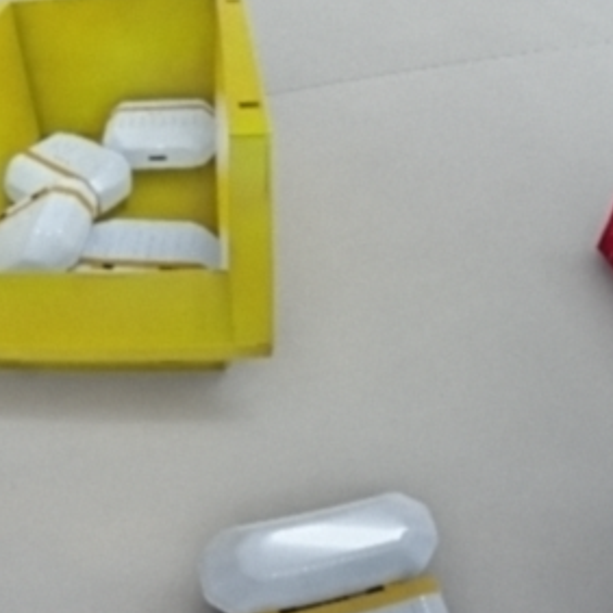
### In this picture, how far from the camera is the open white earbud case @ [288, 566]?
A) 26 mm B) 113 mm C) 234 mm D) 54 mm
B) 113 mm

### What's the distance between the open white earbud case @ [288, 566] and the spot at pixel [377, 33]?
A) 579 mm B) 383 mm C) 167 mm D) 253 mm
B) 383 mm

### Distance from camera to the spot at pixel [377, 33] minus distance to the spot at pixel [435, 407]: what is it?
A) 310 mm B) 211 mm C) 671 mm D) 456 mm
B) 211 mm

